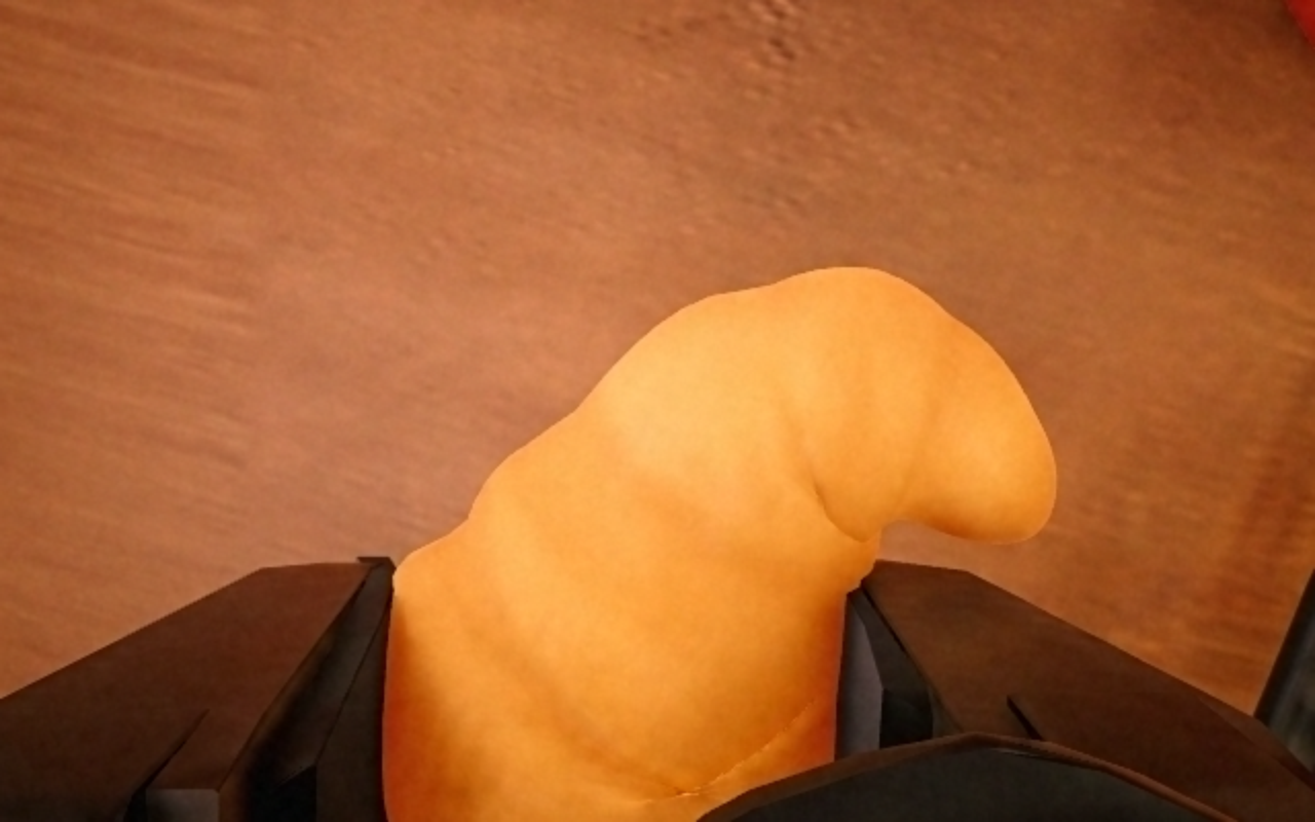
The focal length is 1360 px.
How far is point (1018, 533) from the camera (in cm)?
9.4
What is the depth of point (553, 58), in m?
0.177
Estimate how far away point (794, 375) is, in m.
0.088
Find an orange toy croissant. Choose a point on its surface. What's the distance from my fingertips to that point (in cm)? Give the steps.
Where the fingertips would meet: pixel (617, 698), depth: about 10.7 cm
Orange toy croissant: pixel (705, 553), depth: about 8.9 cm
Forward = object depth - fingertip depth = 8.9 - 10.7 = -1.8 cm
Right of the fingertips: about 0.6 cm
Down from the fingertips: about -1.3 cm
Straight-line distance = sqrt(forward^2 + right^2 + down^2) = sqrt((-1.8)^2 + 0.6^2 + (-1.3)^2) = 2.3 cm
